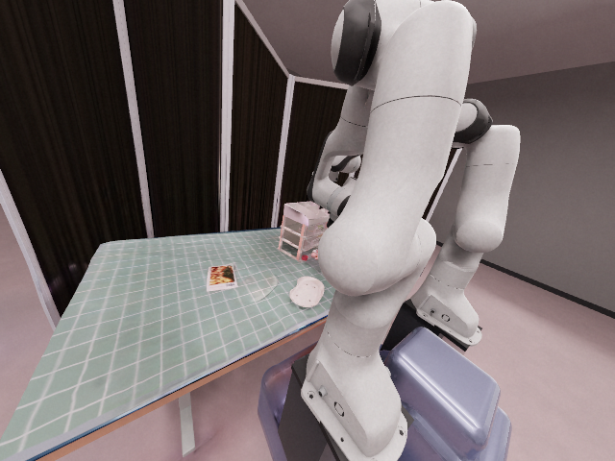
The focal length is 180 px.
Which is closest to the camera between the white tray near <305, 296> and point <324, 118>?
white tray near <305, 296>
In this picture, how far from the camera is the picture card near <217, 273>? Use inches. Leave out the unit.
26.3
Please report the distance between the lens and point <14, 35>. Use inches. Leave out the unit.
20.8
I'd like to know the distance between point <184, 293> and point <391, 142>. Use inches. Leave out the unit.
26.1
